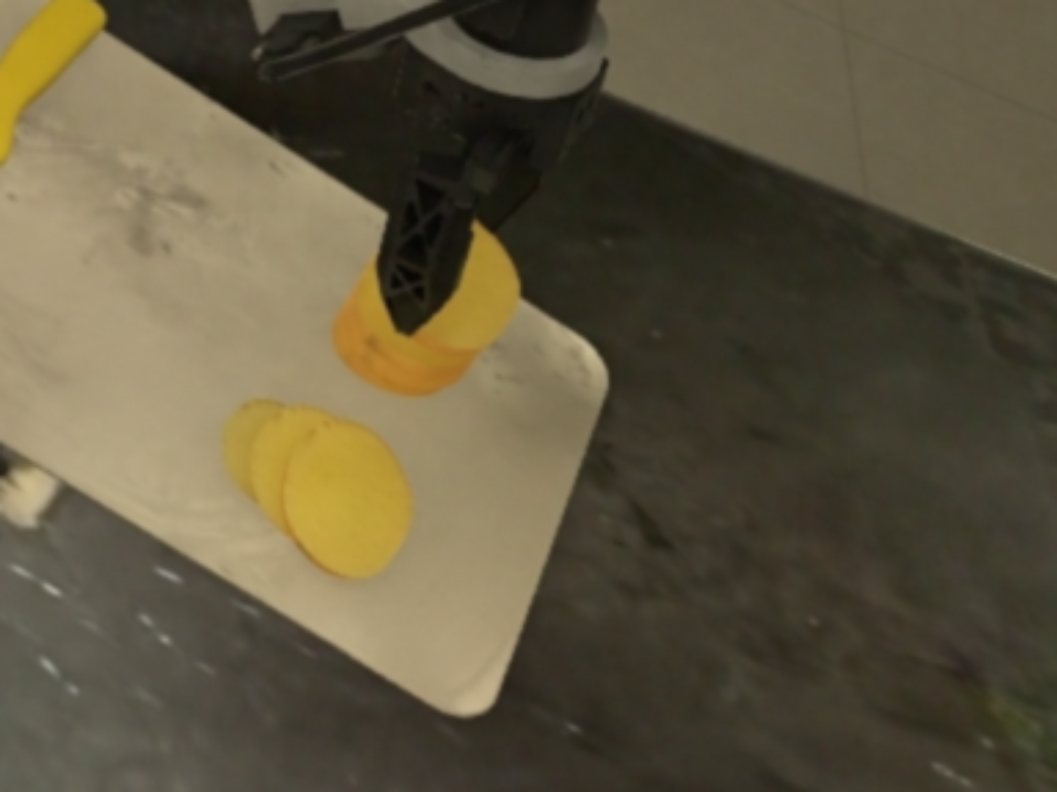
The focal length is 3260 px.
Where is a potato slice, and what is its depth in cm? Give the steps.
Position in the image: (337, 463)
Endpoints: (294, 448), (396, 549)
Size in pixels = √((396 − 294)² + (549 − 448)²) = 144 px
Physical size ≈ 5.0 cm
Distance from the camera = focal length × physical size ÷ size in pixels = 3260 × 5.0 ÷ 144 = 113.2 cm
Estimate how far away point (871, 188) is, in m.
2.956
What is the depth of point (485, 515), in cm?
116.0
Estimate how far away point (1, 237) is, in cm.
111.7
